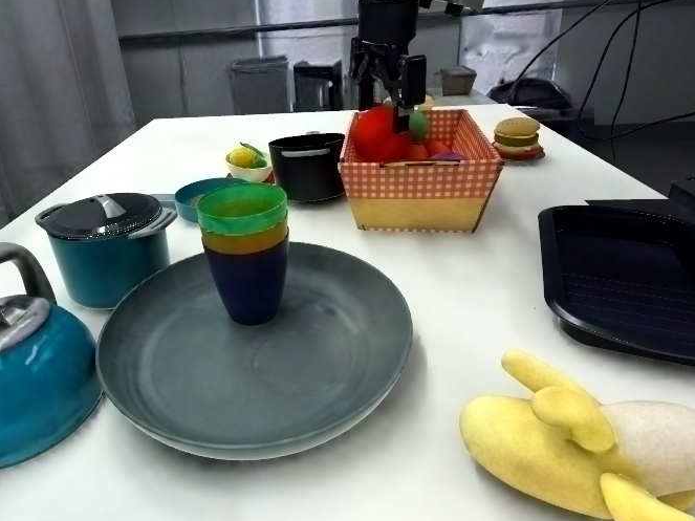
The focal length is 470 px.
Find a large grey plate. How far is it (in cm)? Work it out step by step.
Position in the image: (266, 390)
Opposite edges: (96, 372), (412, 333)
Size in pixels = √((412 − 96)² + (372 − 333)²) = 318 px
Physical size ≈ 24.3 cm
Depth = focal length × physical size / size in pixels = 470 × 24.3 / 318 = 35.9 cm
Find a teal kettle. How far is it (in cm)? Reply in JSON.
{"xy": [18, 384], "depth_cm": 30.9}
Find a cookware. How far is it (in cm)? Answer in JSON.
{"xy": [92, 222], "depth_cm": 44.5}
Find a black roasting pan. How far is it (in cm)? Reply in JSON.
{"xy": [653, 278], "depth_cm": 45.9}
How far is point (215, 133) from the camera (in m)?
1.09
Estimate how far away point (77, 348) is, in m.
0.35
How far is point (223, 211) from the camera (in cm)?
43.6
